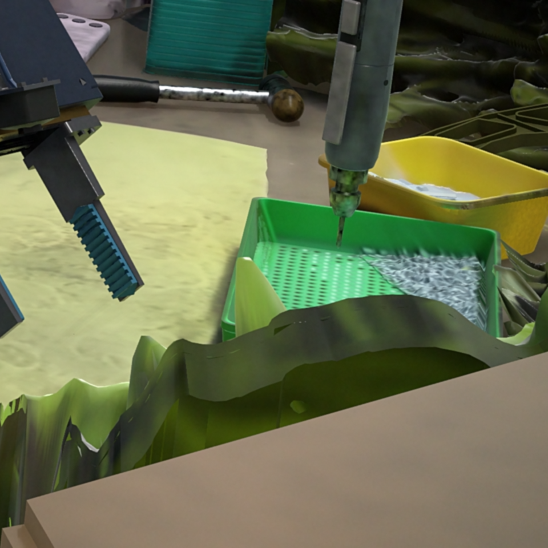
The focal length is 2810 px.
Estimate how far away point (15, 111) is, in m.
1.353
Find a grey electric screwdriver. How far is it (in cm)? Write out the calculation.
Pixel: (356, 54)
Edges: (325, 117), (384, 126)
Size in the image = √((384 - 325)² + (126 - 117)²) = 60 px
Real size ≈ 3.4 cm
Depth = focal length × real size / size in the image = 2810 × 3.4 / 60 = 159.2 cm
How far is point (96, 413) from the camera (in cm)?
96.1
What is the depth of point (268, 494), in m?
0.659
